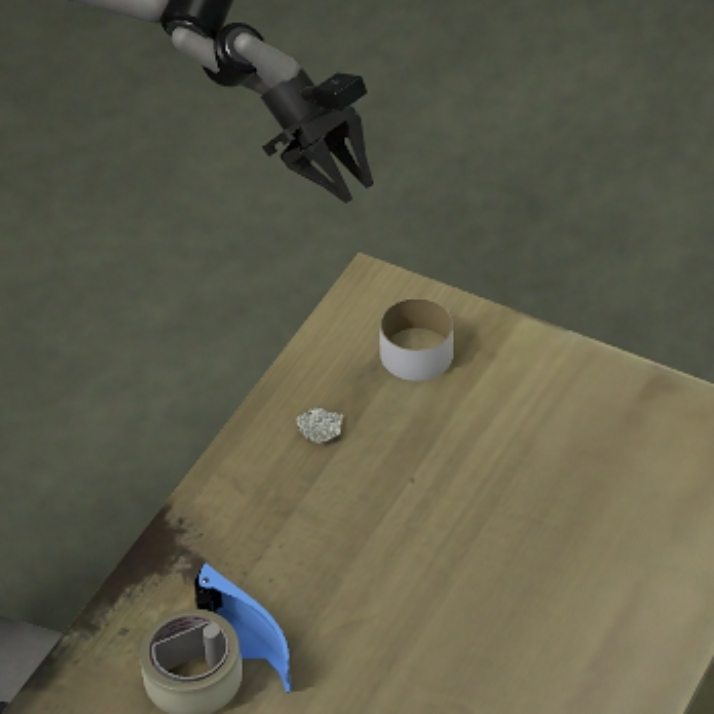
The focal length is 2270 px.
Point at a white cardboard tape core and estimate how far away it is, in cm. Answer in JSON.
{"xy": [390, 323], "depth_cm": 251.1}
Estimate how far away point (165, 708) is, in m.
2.174
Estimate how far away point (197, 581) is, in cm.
222.1
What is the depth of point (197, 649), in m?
2.212
